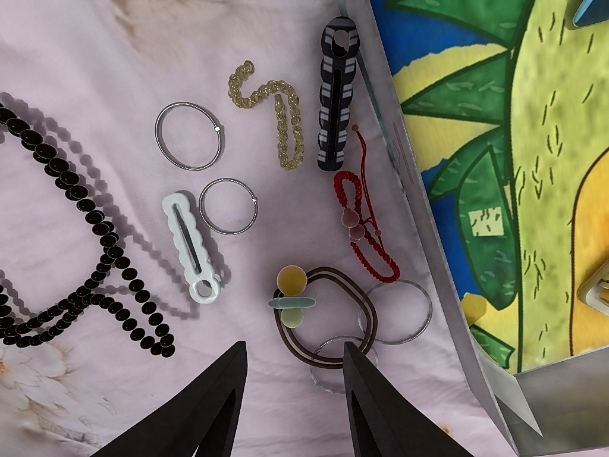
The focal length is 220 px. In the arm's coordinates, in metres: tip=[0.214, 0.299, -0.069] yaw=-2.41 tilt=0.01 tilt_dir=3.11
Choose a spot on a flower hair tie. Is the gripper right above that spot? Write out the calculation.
Flower hair tie: at (290, 315)
Where the gripper would land: (296, 312)
Error right in the image ≈ -0.003 m
Error up in the image ≈ -0.001 m
Image right, in the arm's axes = (cos(yaw), sin(yaw)) = (cos(-2.41), sin(-2.41)) = (-0.744, -0.668)
Image up, in the arm's axes = (-sin(yaw), cos(yaw)) = (0.668, -0.744)
Move = error right × image right + error up × image up = -0.003 × (-0.744, -0.668) + (-0.001) × (0.668, -0.744) = (0.002, 0.003) m
New position = tip + move = (0.214, 0.299) + (0.002, 0.003) = (0.216, 0.302) m
Distance to move = √(0.002² + 0.003²) = 0.004 m
Lined up (within 0.02 m)? 0.004 < 0.02, so yes
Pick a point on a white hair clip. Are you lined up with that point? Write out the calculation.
White hair clip: at (171, 202)
Where the gripper would land: (296, 312)
Error right in the image ≈ -0.064 m
Error up in the image ≈ 0.053 m
Image right, in the arm's axes = (cos(yaw), sin(yaw)) = (cos(-2.41), sin(-2.41)) = (-0.744, -0.668)
Image up, in the arm's axes = (-sin(yaw), cos(yaw)) = (0.668, -0.744)
Move = error right × image right + error up × image up = -0.064 × (-0.744, -0.668) + 0.053 × (0.668, -0.744) = (0.083, 0.003) m
New position = tip + move = (0.214, 0.299) + (0.083, 0.003) = (0.297, 0.302) m
Distance to move = √(0.083² + 0.003²) = 0.083 m
Lined up (within 0.02 m)? 0.083 ≥ 0.02, so no
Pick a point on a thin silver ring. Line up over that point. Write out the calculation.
Thin silver ring: at (202, 194)
Where the gripper would land: (296, 312)
Error right in the image ≈ -0.050 m
Error up in the image ≈ 0.057 m
Image right, in the arm's axes = (cos(yaw), sin(yaw)) = (cos(-2.41), sin(-2.41)) = (-0.744, -0.668)
Image up, in the arm's axes = (-sin(yaw), cos(yaw)) = (0.668, -0.744)
Move = error right × image right + error up × image up = -0.050 × (-0.744, -0.668) + 0.057 × (0.668, -0.744) = (0.075, -0.009) m
New position = tip + move = (0.214, 0.299) + (0.075, -0.009) = (0.289, 0.290) m
Distance to move = √(0.075² + (-0.009)²) = 0.076 m
Lined up already (within 0.02 m)? 0.076 ≥ 0.02, so no
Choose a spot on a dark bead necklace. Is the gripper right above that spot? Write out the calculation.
Dark bead necklace: at (110, 254)
Where the gripper would land: (296, 312)
Error right in the image ≈ -0.089 m
Error up in the image ≈ 0.030 m
Image right, in the arm's axes = (cos(yaw), sin(yaw)) = (cos(-2.41), sin(-2.41)) = (-0.744, -0.668)
Image up, in the arm's axes = (-sin(yaw), cos(yaw)) = (0.668, -0.744)
Move = error right × image right + error up × image up = -0.089 × (-0.744, -0.668) + 0.030 × (0.668, -0.744) = (0.086, 0.037) m
New position = tip + move = (0.214, 0.299) + (0.086, 0.037) = (0.300, 0.336) m
Distance to move = √(0.086² + 0.037²) = 0.094 m
Lined up (within 0.02 m)? 0.094 ≥ 0.02, so no
